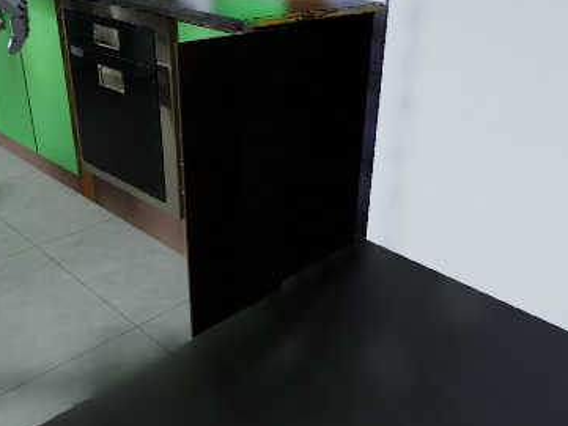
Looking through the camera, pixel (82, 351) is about one hundred fifty-seven centimetres away.
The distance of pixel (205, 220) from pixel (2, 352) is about sixty-two centimetres.
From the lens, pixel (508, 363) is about one hundred fifty-five centimetres away.
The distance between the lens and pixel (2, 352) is one hundred fifty-six centimetres.
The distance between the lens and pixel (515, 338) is one hundred sixty-four centimetres.
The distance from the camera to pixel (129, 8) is one hundred seventy-two centimetres.
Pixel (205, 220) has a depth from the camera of one hundred fifty-one centimetres.
